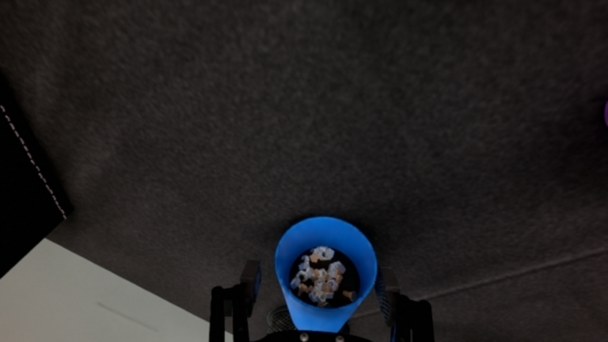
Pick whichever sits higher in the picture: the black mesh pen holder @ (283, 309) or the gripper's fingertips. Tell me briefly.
In the picture, the gripper's fingertips appear higher than the black mesh pen holder @ (283, 309).
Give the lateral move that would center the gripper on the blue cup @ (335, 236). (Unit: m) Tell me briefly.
Looks like 0.012 m to the right.
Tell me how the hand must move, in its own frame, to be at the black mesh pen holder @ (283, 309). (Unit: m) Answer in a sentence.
The gripper should go 0.032 m to the left, 0.106 m down and 0.068 m forward.
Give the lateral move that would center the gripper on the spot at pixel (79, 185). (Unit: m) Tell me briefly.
Looks like 0.179 m to the left.
